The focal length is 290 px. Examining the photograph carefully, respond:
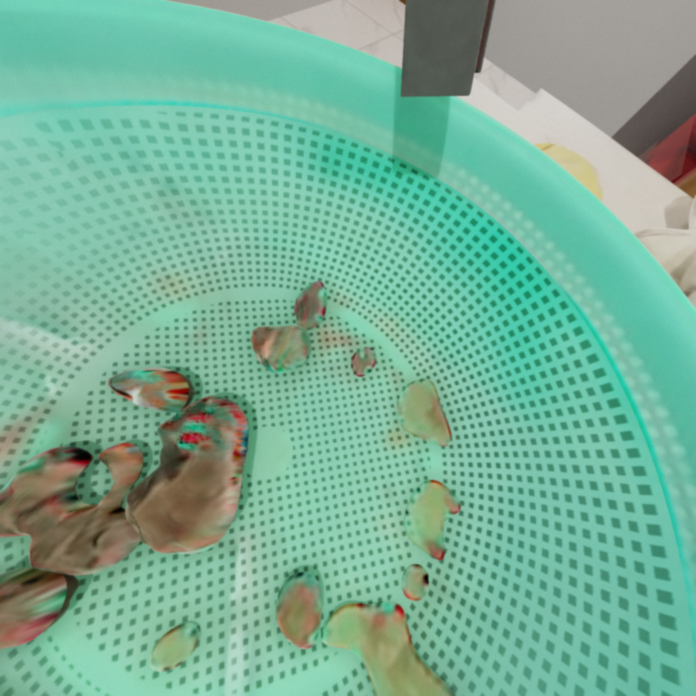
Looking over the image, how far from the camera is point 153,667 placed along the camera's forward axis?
0.106 m

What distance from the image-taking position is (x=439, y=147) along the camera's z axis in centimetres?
12.5

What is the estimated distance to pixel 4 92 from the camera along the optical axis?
0.090m

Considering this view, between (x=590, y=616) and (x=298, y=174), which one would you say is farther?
(x=298, y=174)

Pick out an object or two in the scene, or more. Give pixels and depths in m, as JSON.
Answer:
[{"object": "food scrap", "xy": [156, 380], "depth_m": 0.127}, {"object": "brown scrap", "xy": [174, 508], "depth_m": 0.110}]

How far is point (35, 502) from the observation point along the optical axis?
0.351ft

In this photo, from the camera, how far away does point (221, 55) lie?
10.6 cm

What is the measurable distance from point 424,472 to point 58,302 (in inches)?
7.44

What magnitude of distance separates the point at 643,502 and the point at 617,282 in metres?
0.077

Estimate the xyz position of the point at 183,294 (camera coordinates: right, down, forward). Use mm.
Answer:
(-88, -29, 156)

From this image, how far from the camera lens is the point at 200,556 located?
125mm

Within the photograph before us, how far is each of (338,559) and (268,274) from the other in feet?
0.492

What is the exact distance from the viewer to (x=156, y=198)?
133 mm

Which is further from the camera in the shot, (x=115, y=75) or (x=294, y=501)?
(x=294, y=501)

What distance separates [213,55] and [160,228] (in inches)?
2.90

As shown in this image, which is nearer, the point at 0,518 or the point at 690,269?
the point at 0,518

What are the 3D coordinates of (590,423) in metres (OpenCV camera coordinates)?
(0.096, 0.030, 0.116)

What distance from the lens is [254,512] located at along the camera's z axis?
0.446 feet
